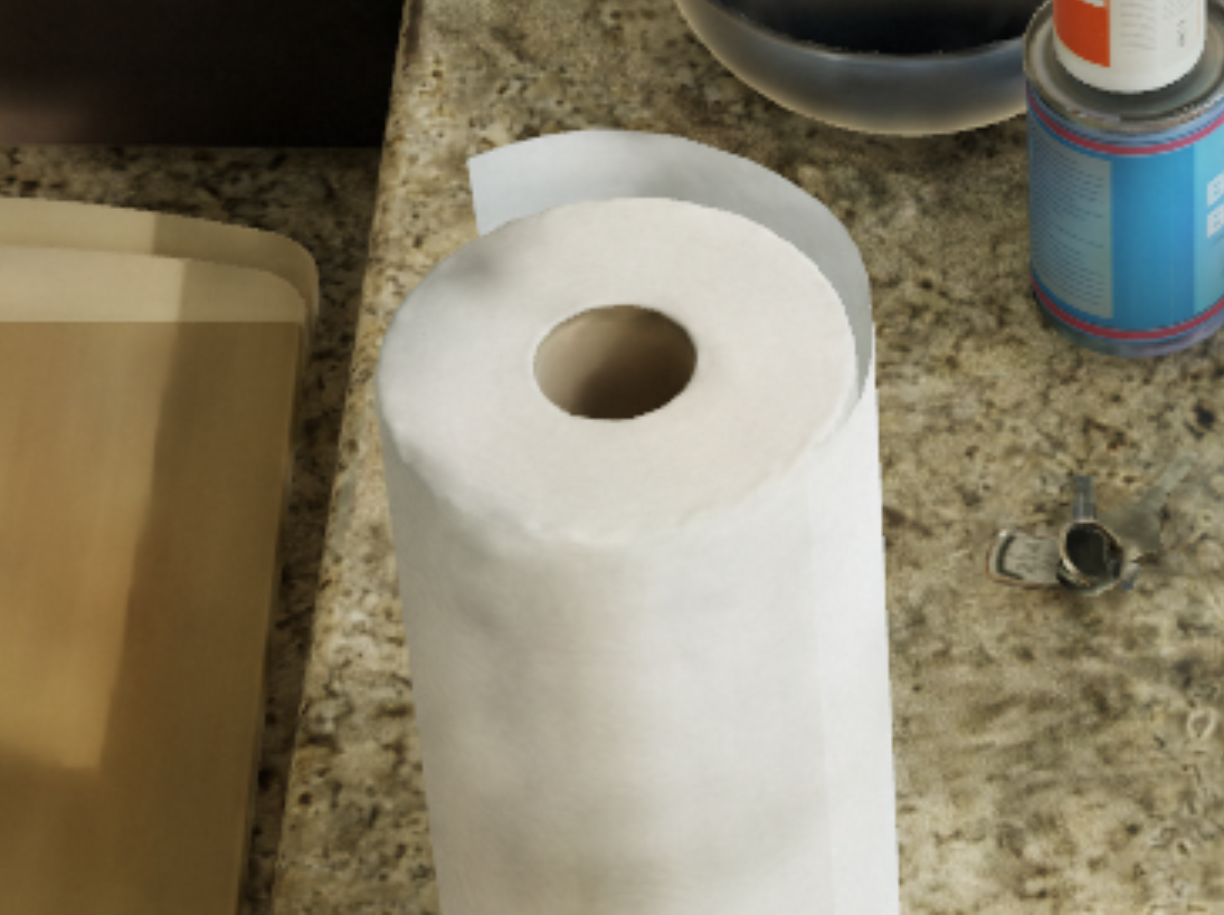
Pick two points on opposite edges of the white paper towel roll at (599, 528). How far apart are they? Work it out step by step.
Real size ≈ 14.4 cm
Edge pixels: (393, 538), (881, 516)
Size in the image = √((881 - 393)² + (538 - 516)²) = 488 px
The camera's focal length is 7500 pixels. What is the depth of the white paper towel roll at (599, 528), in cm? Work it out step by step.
Depth = focal length · real size / size in the image = 7500 · 14.4 / 488 = 221.3 cm
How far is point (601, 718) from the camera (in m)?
2.19
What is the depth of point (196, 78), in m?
2.80
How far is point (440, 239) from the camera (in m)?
2.62
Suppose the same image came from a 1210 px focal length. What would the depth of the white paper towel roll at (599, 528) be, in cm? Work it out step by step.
Depth = focal length · real size / size in the image = 1210 · 14.4 / 488 = 35.7 cm
